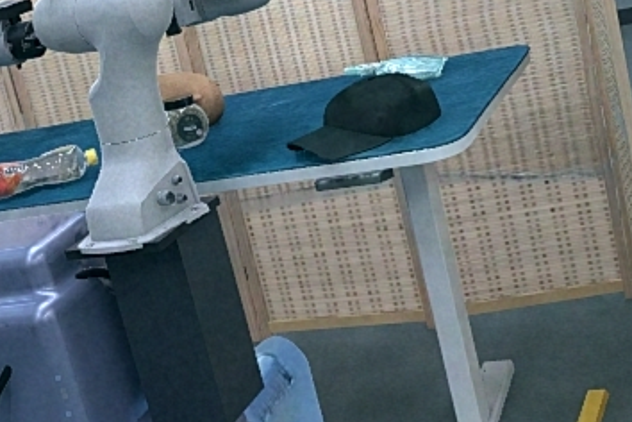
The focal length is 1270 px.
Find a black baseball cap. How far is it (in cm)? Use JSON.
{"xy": [352, 111], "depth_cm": 216.0}
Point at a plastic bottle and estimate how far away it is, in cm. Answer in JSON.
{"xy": [41, 167], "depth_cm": 244.7}
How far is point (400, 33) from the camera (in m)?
3.03
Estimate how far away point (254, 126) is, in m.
2.54
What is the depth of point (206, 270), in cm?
200.4
